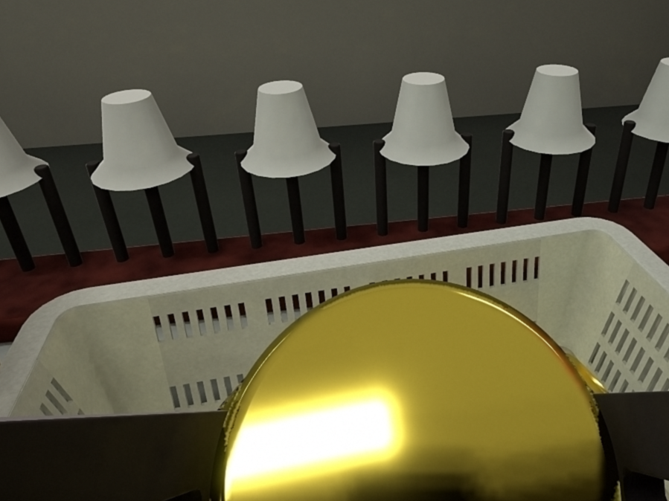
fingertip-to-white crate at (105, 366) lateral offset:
Left: 24.1 centimetres.
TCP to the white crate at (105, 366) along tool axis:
34.4 centimetres.
